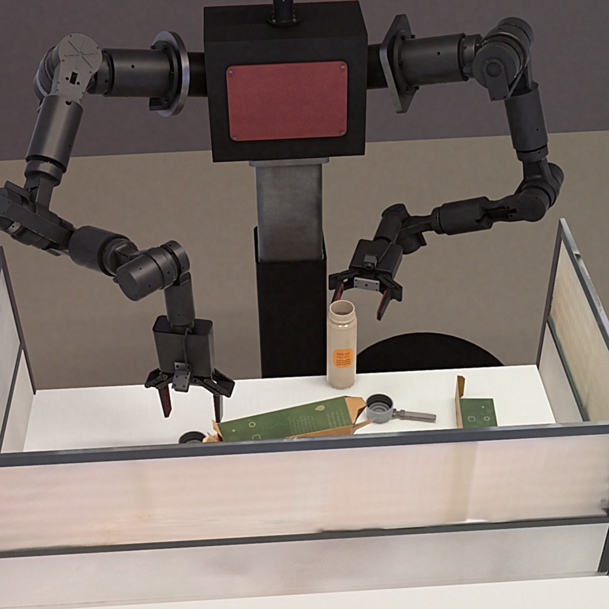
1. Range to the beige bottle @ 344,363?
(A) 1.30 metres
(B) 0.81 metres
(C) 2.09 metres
C
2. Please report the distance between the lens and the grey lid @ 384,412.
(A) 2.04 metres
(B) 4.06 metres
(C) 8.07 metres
A
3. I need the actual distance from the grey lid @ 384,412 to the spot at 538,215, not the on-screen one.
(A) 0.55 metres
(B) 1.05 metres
A
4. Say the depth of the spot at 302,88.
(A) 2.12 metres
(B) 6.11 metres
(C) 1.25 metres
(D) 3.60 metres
A
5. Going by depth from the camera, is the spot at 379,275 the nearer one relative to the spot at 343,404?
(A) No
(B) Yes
A
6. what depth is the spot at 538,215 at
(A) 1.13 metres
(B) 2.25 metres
B
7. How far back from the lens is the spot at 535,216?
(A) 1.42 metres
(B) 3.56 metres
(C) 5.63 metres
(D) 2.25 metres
D
